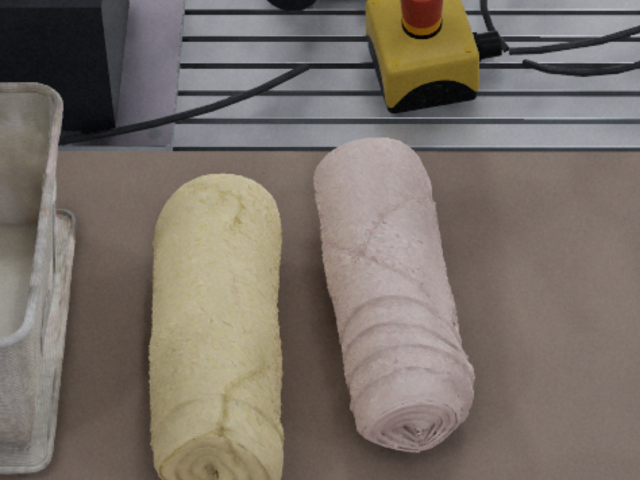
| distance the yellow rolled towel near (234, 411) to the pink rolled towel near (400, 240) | 0.17 meters |
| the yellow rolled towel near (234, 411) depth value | 1.72 meters |
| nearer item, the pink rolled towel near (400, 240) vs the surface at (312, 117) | The pink rolled towel near (400, 240) |
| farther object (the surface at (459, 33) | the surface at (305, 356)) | The surface at (459, 33) |
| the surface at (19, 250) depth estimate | 1.90 meters |
